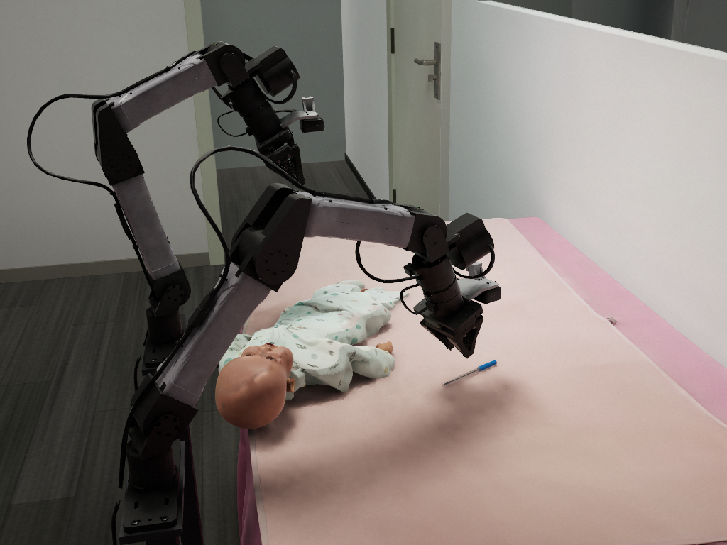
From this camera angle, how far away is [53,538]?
2.244 meters

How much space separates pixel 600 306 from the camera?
5.591 feet

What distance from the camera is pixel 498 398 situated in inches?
54.31

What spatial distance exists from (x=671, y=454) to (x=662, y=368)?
26.8 cm

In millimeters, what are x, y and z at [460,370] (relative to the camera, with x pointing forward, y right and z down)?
(1470, 170, 171)

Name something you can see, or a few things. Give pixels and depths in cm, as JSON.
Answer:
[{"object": "baby doll", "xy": [315, 356], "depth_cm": 140.2}]

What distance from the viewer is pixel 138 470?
114.8 cm

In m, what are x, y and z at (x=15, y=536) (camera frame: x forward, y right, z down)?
(2.256, -0.933, 0.708)

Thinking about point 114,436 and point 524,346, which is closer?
point 524,346

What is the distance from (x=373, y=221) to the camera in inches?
47.24

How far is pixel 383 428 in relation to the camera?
1.308 metres

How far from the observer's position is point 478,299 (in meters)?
1.378

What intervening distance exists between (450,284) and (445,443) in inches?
9.55

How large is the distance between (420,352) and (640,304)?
1.623ft

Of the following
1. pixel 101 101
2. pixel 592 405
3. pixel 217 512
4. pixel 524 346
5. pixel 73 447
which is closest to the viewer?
pixel 592 405

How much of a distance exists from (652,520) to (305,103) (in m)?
0.918

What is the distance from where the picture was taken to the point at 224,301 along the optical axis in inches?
44.43

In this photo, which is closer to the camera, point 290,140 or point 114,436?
point 290,140
